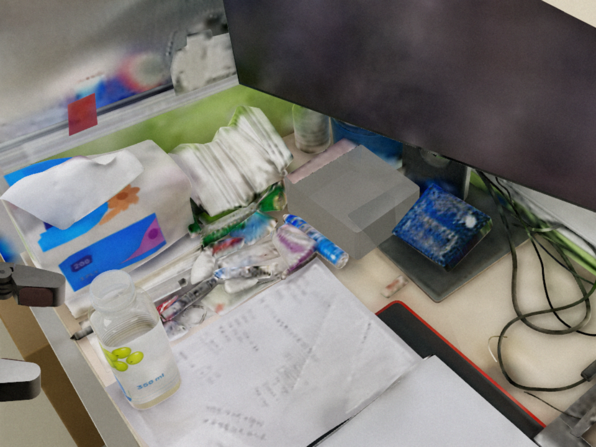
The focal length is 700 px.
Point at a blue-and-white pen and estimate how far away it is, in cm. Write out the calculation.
Pixel: (219, 274)
Opposite edges: (213, 274), (271, 271)
Size in the image = √((271 - 213)² + (274 - 271)²) = 58 px
True size ≈ 7.5 cm
Distance = focal length · true size / size in the image = 700 · 7.5 / 58 = 90.5 cm
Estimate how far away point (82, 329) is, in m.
0.84
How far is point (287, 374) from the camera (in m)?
0.82
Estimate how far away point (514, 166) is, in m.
0.83
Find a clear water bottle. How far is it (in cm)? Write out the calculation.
Pixel: (120, 334)
Opposite edges: (105, 357), (165, 331)
Size in the image = √((165 - 105)² + (357 - 331)²) = 65 px
True size ≈ 6.4 cm
Distance = focal length · true size / size in the image = 700 · 6.4 / 65 = 68.9 cm
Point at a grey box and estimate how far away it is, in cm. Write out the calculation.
Pixel: (344, 177)
Opposite edges: (304, 163), (394, 227)
Size in the image = √((394 - 304)² + (227 - 163)²) = 110 px
True size ≈ 15.7 cm
Distance = focal length · true size / size in the image = 700 · 15.7 / 110 = 99.9 cm
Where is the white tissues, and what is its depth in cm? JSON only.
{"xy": [228, 161], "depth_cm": 97.2}
